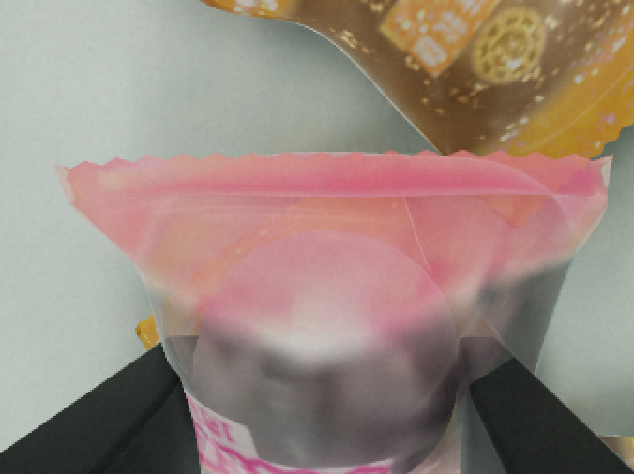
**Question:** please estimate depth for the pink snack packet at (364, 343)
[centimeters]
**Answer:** 7.3

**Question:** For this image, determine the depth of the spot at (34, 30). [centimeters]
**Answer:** 13.9

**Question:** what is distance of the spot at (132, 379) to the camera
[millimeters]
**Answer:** 81

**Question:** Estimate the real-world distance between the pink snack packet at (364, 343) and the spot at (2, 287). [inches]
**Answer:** 4.2

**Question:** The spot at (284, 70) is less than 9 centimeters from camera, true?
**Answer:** no

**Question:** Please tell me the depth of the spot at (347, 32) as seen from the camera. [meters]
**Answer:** 0.112

